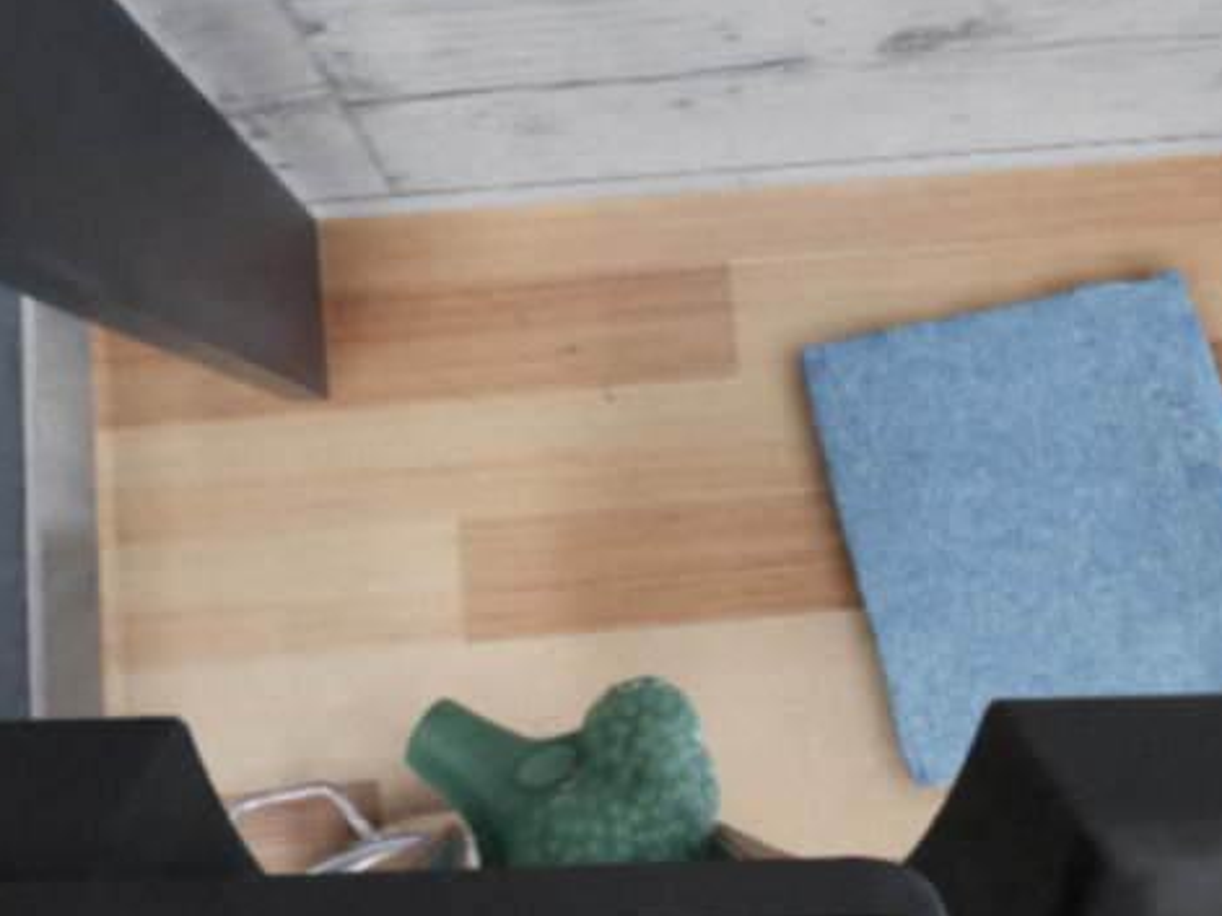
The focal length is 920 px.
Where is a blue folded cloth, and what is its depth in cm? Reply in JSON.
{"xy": [966, 499], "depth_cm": 22.4}
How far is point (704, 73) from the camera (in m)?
0.169
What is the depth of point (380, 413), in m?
0.229
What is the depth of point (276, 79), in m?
0.158
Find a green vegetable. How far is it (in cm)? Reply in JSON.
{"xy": [621, 810], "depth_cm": 13.2}
